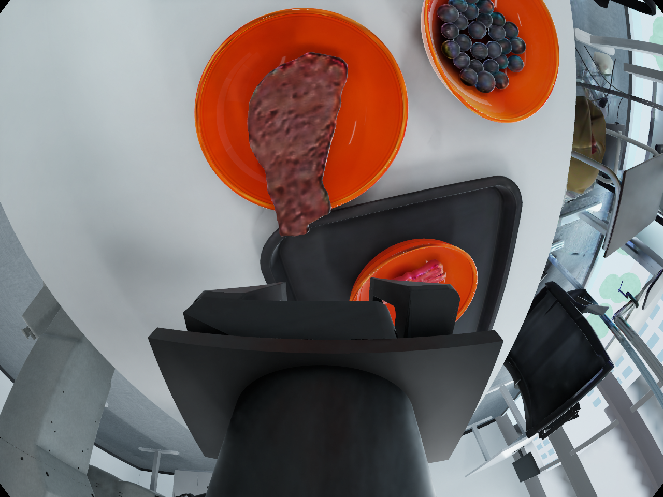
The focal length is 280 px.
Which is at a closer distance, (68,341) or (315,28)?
(315,28)

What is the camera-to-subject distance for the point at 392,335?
74mm

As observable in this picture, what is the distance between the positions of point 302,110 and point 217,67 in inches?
2.76

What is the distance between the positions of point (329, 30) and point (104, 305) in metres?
0.424

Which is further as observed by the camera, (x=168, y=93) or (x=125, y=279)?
(x=125, y=279)

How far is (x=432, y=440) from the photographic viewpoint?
80mm

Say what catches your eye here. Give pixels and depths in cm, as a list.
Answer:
- meat slab (302, 91): 17.8 cm

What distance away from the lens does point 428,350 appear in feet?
0.217

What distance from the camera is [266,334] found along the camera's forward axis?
7.9 centimetres

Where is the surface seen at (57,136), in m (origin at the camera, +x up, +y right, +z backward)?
(0.119, -0.292, -0.179)

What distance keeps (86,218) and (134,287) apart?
0.354 ft

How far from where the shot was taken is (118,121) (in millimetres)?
194

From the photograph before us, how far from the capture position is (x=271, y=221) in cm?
27.8

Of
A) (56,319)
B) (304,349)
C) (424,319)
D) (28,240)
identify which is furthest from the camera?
(56,319)

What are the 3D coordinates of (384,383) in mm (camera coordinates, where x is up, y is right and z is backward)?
(-35, 14, -67)

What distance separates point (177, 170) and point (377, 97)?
7.55 inches

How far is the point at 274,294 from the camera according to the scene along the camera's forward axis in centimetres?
13.9

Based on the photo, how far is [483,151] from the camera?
26.7cm
